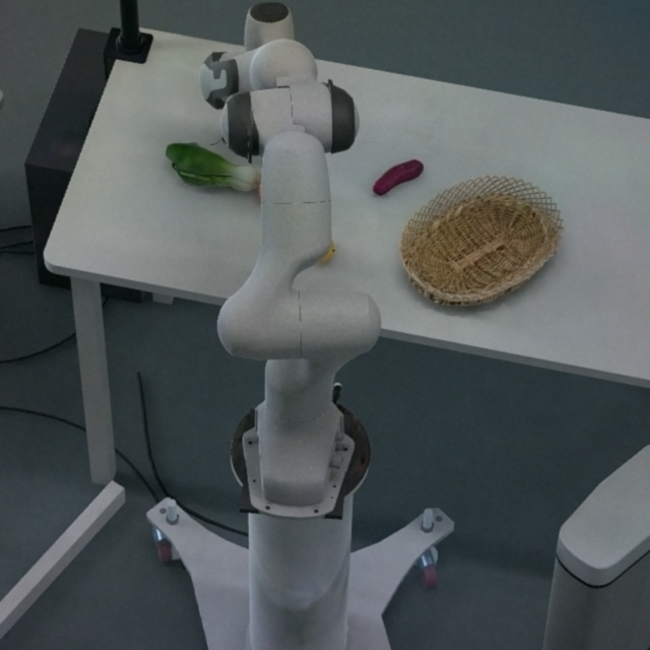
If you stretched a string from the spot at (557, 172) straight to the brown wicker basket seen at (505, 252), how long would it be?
0.22 metres
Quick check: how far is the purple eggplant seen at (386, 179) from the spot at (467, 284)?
0.27 metres
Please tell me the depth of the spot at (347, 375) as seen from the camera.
5.26 metres
